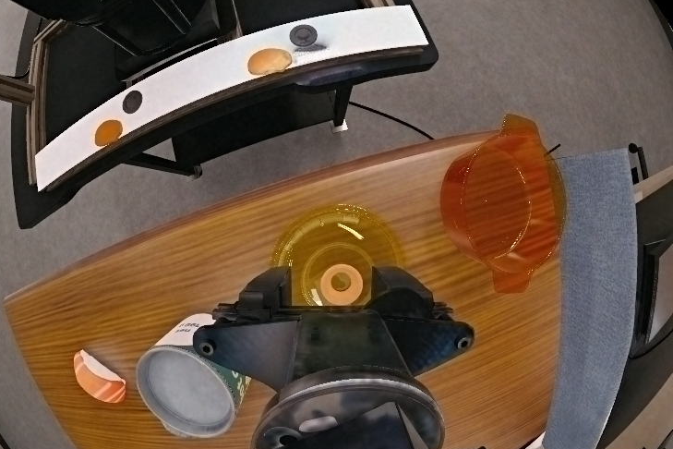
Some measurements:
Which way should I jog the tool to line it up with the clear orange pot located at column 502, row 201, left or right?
I'd say right.
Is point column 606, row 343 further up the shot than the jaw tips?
No.
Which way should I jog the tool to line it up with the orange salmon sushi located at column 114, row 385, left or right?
I'd say left.
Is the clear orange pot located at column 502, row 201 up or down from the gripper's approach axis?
Move the gripper up.
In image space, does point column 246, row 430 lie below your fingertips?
Yes.
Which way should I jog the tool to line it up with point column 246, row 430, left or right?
I'd say left.
